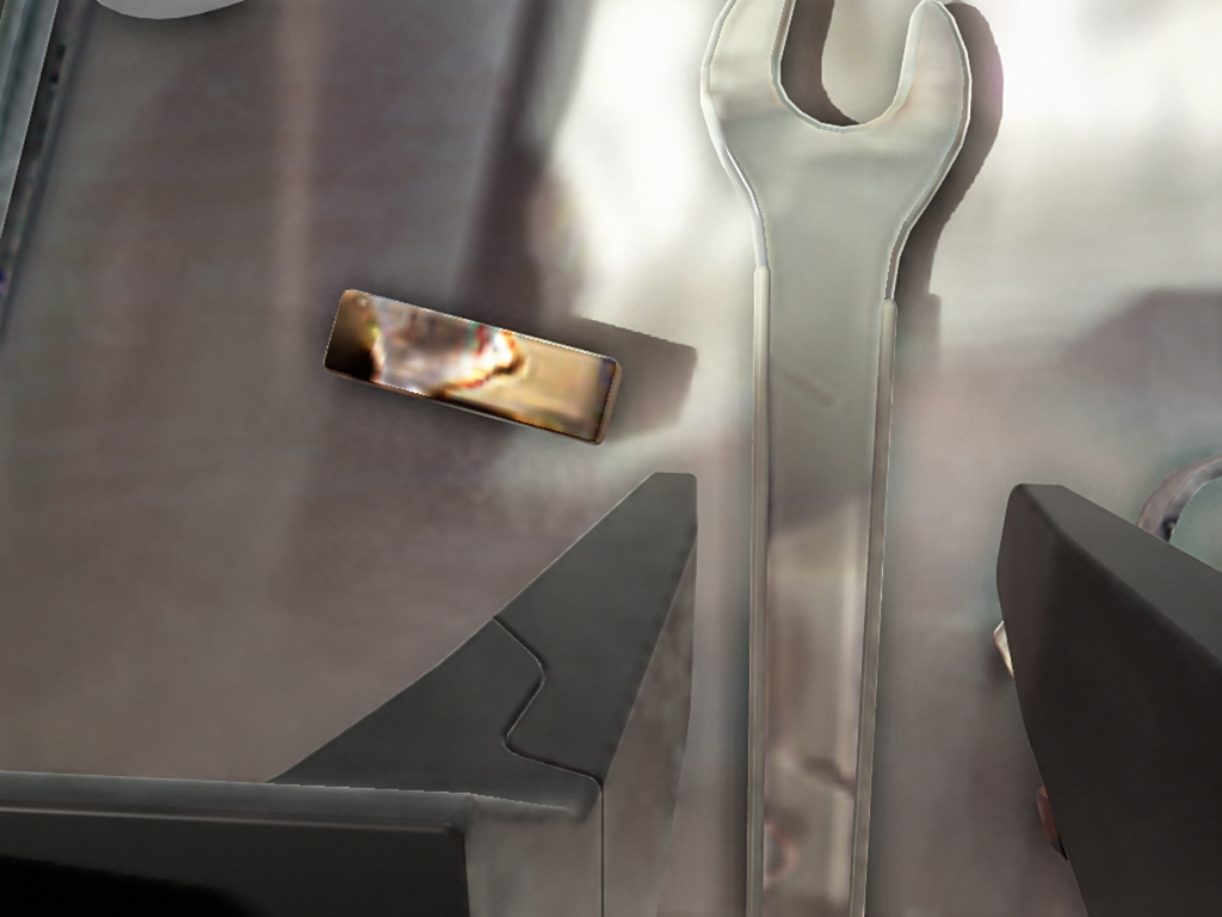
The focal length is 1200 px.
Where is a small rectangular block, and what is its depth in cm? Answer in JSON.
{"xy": [588, 387], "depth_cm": 12.2}
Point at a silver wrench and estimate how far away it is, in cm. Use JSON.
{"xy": [833, 471], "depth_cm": 12.2}
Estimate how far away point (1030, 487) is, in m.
0.10
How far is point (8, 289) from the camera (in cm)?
13.5
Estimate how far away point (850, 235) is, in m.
0.12
